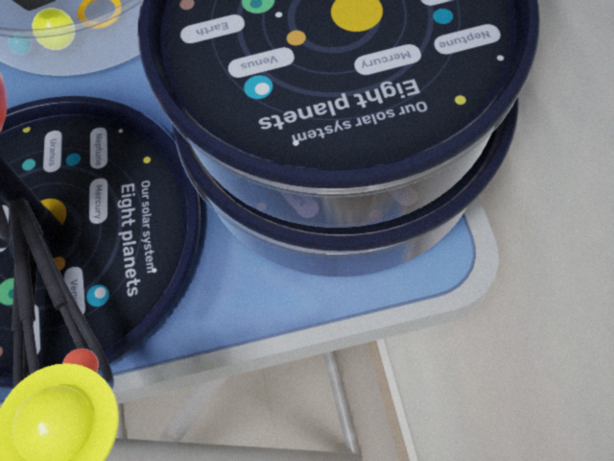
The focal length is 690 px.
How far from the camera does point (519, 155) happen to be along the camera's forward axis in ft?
0.904

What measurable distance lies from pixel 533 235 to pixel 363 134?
11.1 cm

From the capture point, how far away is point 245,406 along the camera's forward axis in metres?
0.998

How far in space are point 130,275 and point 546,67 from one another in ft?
0.558

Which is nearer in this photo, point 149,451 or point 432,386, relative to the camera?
point 149,451

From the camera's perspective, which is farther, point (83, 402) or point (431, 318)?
point (431, 318)

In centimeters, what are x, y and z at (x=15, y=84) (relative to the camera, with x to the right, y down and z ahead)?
(-13.3, -6.7, 31.7)

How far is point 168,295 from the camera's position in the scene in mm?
259

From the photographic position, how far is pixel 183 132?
0.666 ft

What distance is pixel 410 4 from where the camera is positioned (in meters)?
0.224

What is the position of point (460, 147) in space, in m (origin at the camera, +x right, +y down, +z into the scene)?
(0.043, -0.023, 0.193)

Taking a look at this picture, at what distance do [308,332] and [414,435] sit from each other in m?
0.598

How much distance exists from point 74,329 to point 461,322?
10.85 inches

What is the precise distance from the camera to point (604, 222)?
21.7 centimetres

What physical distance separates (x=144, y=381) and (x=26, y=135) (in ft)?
0.407

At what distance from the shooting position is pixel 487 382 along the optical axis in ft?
1.345

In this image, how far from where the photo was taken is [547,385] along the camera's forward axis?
306 millimetres

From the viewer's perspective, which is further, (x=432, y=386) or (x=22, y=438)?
(x=432, y=386)

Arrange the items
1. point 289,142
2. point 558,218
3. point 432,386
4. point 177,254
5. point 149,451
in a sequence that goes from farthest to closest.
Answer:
point 432,386 > point 149,451 > point 177,254 > point 558,218 > point 289,142

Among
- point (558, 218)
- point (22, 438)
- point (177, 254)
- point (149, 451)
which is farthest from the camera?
point (149, 451)

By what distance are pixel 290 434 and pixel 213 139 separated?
0.840 meters

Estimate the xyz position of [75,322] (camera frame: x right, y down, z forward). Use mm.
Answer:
(-78, 31, 231)

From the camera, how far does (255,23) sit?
224mm
